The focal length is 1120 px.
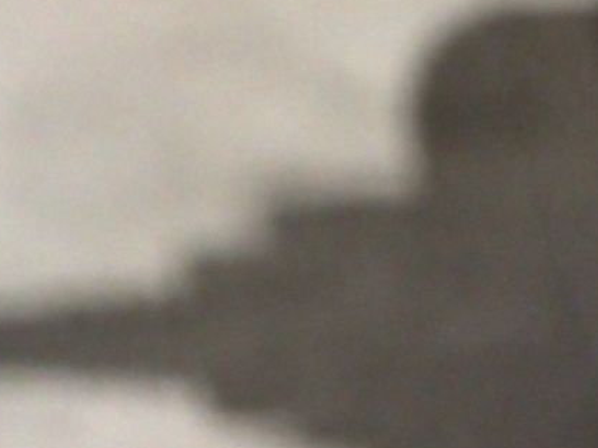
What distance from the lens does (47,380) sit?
88 mm

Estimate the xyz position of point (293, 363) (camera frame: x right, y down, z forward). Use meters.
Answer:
(0.000, 0.011, 0.085)

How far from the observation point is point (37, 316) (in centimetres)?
8.6

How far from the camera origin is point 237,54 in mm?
77

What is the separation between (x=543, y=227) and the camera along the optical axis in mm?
79

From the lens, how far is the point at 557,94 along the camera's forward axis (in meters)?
0.08

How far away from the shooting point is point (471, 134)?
0.255 feet

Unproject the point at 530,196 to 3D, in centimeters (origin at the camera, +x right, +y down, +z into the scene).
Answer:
(1.7, -0.2, 7.9)

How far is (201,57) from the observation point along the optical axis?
78mm

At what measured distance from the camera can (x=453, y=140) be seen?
7.8cm

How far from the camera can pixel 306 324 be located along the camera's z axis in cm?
8.4

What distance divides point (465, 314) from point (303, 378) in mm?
13

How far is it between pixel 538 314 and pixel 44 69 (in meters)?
0.04

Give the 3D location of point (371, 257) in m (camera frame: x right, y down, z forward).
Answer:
(0.005, 0.002, 0.082)
